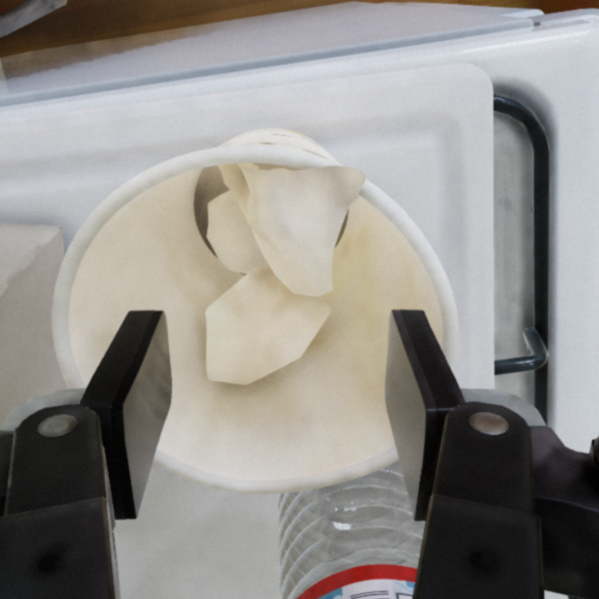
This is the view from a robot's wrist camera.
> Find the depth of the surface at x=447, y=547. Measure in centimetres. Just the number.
6.9
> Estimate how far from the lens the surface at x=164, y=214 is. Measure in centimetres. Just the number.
21.0
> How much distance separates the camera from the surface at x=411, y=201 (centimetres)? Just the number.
25.5
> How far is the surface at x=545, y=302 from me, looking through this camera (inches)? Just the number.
12.5
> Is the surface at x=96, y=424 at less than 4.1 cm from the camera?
no
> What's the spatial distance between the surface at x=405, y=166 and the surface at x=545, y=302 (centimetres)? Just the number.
11.4
